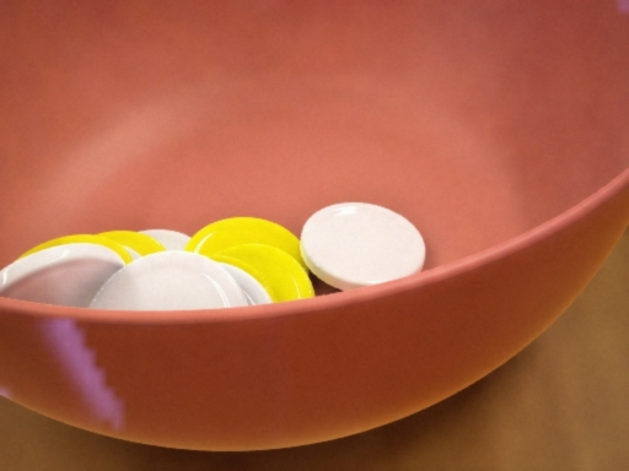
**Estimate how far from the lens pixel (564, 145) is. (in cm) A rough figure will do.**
~19 cm

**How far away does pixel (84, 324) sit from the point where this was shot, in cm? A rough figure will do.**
~10 cm

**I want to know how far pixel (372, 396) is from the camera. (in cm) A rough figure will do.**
~12 cm

